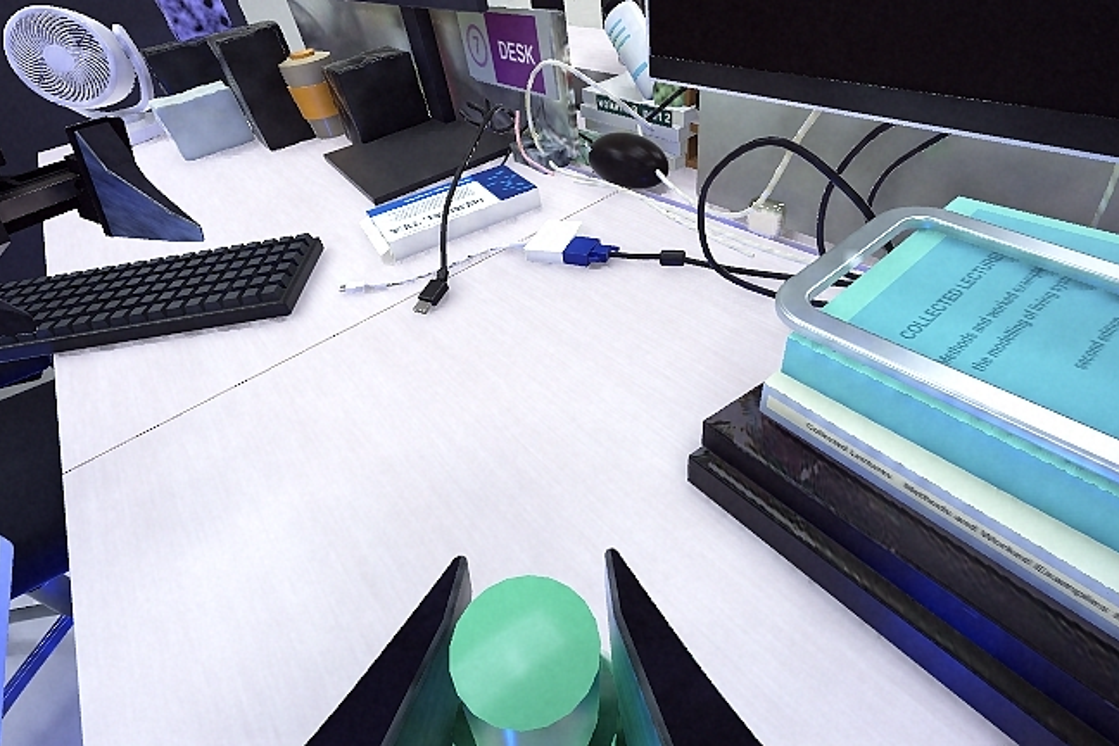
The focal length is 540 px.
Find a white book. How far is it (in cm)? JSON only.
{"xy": [988, 513], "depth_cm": 21.6}
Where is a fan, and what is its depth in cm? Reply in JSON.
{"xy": [92, 68], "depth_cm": 105.0}
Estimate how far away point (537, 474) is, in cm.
34.9
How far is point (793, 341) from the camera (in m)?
0.270
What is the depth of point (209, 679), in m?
0.280
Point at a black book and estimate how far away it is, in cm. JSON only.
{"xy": [1000, 698], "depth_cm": 21.1}
